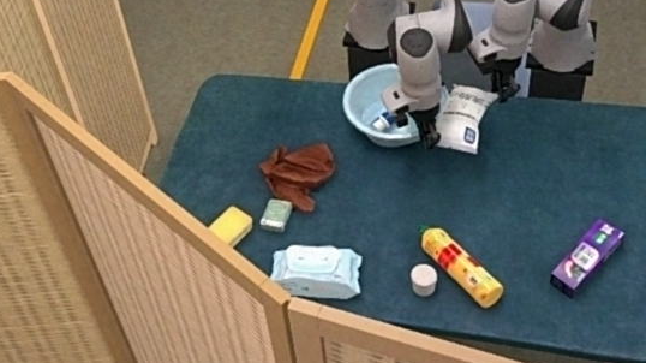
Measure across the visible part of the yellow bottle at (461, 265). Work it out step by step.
Real size ≈ 20.5 cm
Edges: (426, 231), (496, 300)
Size in the image = √((496 − 426)² + (300 − 231)²) = 98 px
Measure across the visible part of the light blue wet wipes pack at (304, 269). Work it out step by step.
Real size ≈ 18.9 cm
Edges: (272, 268), (358, 273)
Size in the image = √((358 − 272)² + (273 − 268)²) = 86 px
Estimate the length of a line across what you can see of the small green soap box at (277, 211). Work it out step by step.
Real size ≈ 7.9 cm
Edges: (270, 230), (282, 200)
Size in the image = √((282 − 270)² + (230 − 200)²) = 32 px
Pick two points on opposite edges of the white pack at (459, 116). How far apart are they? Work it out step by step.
Real size ≈ 9.0 cm
Edges: (442, 110), (477, 124)
Size in the image = √((477 − 442)² + (124 − 110)²) = 38 px
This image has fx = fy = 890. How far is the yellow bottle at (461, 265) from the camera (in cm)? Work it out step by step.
Depth = focal length × real size ÷ size in the image = 890 × 20.5 ÷ 98 = 186.2 cm
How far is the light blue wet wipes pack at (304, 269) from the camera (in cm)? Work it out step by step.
Depth = focal length × real size ÷ size in the image = 890 × 18.9 ÷ 86 = 195.6 cm
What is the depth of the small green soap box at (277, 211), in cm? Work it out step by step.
Depth = focal length × real size ÷ size in the image = 890 × 7.9 ÷ 32 = 219.7 cm
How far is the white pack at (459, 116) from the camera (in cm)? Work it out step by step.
Depth = focal length × real size ÷ size in the image = 890 × 9.0 ÷ 38 = 210.8 cm
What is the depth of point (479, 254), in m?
1.980
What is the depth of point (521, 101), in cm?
229.9
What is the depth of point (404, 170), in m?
2.180
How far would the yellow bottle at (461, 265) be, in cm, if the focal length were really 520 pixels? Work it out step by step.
Depth = focal length × real size ÷ size in the image = 520 × 20.5 ÷ 98 = 108.8 cm
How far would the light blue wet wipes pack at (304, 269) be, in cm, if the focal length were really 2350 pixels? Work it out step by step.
Depth = focal length × real size ÷ size in the image = 2350 × 18.9 ÷ 86 = 516.5 cm
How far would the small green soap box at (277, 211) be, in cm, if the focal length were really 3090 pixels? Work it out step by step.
Depth = focal length × real size ÷ size in the image = 3090 × 7.9 ÷ 32 = 762.8 cm
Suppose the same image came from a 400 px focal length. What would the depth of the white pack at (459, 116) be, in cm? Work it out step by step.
Depth = focal length × real size ÷ size in the image = 400 × 9.0 ÷ 38 = 94.7 cm
